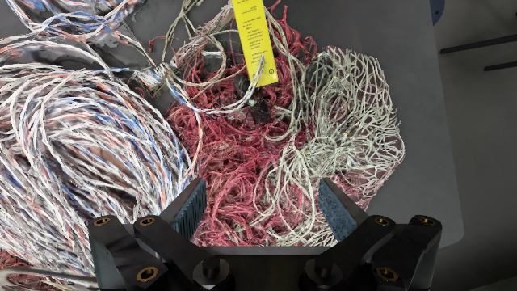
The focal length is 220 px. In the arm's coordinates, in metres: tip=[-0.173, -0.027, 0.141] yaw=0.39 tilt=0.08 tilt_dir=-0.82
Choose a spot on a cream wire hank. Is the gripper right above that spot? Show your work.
Cream wire hank: pixel (372, 152)
Going straight down, the gripper lands at: (258, 147)
Gap right in the picture ≈ 0.163 m
Gap up in the picture ≈ -0.015 m
Picture right, in the arm's axes = (cos(yaw), sin(yaw)) = (cos(0.39), sin(0.39)) = (0.925, 0.380)
Picture up, in the arm's axes = (-sin(yaw), cos(yaw)) = (-0.380, 0.925)
Move = gap right · picture right + gap up · picture up = 0.163 · (0.925, 0.380) + (-0.015) · (-0.380, 0.925) = (0.156, 0.048) m
Goal = tip + move = (-0.173, -0.027) + (0.156, 0.048) = (-0.017, 0.021) m
Distance to move = √(0.156² + 0.048²) = 0.163 m
Lined up (within 0.02 m)? 0.163 ≥ 0.02, so no
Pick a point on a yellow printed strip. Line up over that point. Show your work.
Yellow printed strip: pixel (258, 27)
Going straight down, the gripper lands at: (258, 147)
Gap right in the picture ≈ 0.000 m
Gap up in the picture ≈ 0.136 m
Picture right, in the arm's axes = (cos(yaw), sin(yaw)) = (cos(0.39), sin(0.39)) = (0.925, 0.380)
Picture up, in the arm's axes = (-sin(yaw), cos(yaw)) = (-0.380, 0.925)
Move = gap right · picture right + gap up · picture up = 0.000 · (0.925, 0.380) + 0.136 · (-0.380, 0.925) = (-0.052, 0.126) m
Goal = tip + move = (-0.173, -0.027) + (-0.052, 0.126) = (-0.225, 0.099) m
Distance to move = √((-0.052)² + 0.126²) = 0.136 m
Lined up before moving (within 0.02 m)? 0.136 ≥ 0.02, so no
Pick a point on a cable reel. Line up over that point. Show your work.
Cable reel: pixel (82, 280)
Going straight down, the gripper lands at: (258, 147)
Gap right in the picture ≈ -0.191 m
Gap up in the picture ≈ -0.125 m
Picture right, in the arm's axes = (cos(yaw), sin(yaw)) = (cos(0.39), sin(0.39)) = (0.925, 0.380)
Picture up, in the arm's axes = (-sin(yaw), cos(yaw)) = (-0.380, 0.925)
Move = gap right · picture right + gap up · picture up = -0.191 · (0.925, 0.380) + (-0.125) · (-0.380, 0.925) = (-0.129, -0.188) m
Goal = tip + move = (-0.173, -0.027) + (-0.129, -0.188) = (-0.302, -0.215) m
Distance to move = √((-0.129)² + (-0.188)²) = 0.228 m
Lined up before moving (within 0.02 m)? 0.228 ≥ 0.02, so no
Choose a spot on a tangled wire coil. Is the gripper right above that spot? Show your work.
Tangled wire coil: pixel (85, 9)
Going straight down, the gripper lands at: (258, 147)
Gap right in the picture ≈ -0.203 m
Gap up in the picture ≈ 0.161 m
Picture right, in the arm's axes = (cos(yaw), sin(yaw)) = (cos(0.39), sin(0.39)) = (0.925, 0.380)
Picture up, in the arm's axes = (-sin(yaw), cos(yaw)) = (-0.380, 0.925)
Move = gap right · picture right + gap up · picture up = -0.203 · (0.925, 0.380) + 0.161 · (-0.380, 0.925) = (-0.249, 0.072) m
Goal = tip + move = (-0.173, -0.027) + (-0.249, 0.072) = (-0.422, 0.045) m
Distance to move = √((-0.249)² + 0.072²) = 0.259 m
Lined up (within 0.02 m)? 0.259 ≥ 0.02, so no
